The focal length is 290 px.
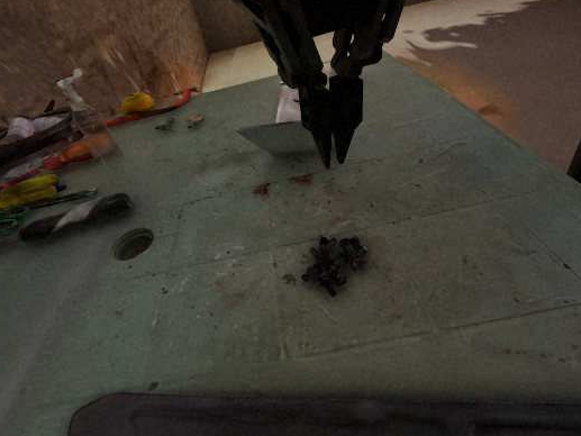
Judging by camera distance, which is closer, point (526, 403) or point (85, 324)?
point (526, 403)

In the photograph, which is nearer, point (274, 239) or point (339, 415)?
point (339, 415)

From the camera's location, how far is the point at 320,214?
0.904 feet

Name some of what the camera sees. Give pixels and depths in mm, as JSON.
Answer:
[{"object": "clear bottle", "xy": [111, 146], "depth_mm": 406}, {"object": "orange handled screwdriver", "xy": [54, 160], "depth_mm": 424}, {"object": "dark oval ring", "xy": [5, 154], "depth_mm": 469}, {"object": "orange curved band", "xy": [132, 117], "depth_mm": 533}]

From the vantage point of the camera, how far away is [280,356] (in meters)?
0.19

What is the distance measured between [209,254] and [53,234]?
19.9 cm

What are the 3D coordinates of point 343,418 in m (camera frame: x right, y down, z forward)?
(0.027, 0.104, 0.152)

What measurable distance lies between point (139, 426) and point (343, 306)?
0.475ft

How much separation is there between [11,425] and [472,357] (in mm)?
290

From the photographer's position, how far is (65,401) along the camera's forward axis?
187mm

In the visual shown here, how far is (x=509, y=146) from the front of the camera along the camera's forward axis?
0.30m

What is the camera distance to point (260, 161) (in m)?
0.36

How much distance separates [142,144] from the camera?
1.505 feet

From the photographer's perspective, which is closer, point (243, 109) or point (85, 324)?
point (85, 324)

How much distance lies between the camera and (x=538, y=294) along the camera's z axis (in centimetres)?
19.0

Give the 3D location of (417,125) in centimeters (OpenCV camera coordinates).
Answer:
(15.1, -11.0, 35.6)

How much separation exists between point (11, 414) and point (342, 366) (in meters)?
0.22

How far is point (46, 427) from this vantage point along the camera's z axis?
17.7cm
